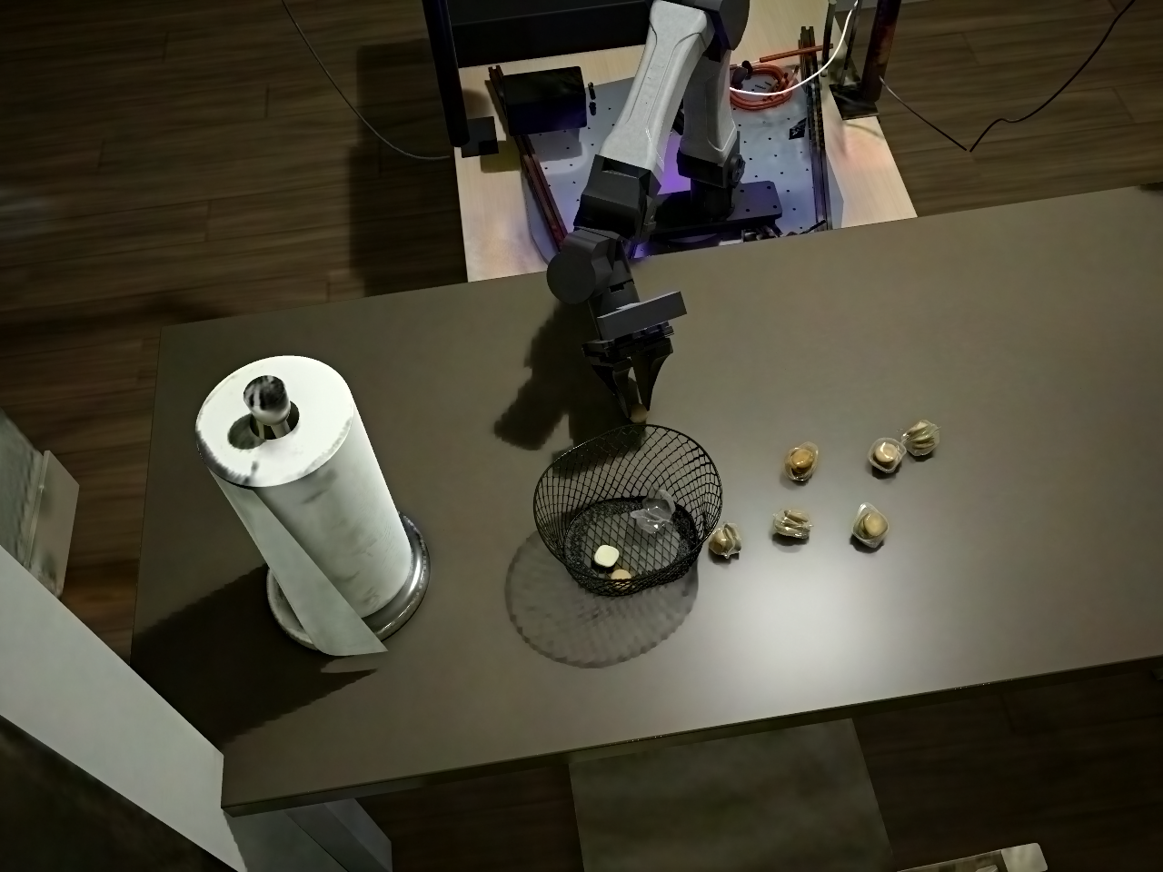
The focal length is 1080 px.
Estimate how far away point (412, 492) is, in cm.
126.0
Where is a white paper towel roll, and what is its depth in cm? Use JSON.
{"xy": [345, 533], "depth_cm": 101.5}
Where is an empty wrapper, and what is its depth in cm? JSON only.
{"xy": [651, 510], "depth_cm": 122.4}
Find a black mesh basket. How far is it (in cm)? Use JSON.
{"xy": [637, 581], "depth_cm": 112.2}
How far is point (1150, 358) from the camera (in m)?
1.308
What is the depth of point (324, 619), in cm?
107.7
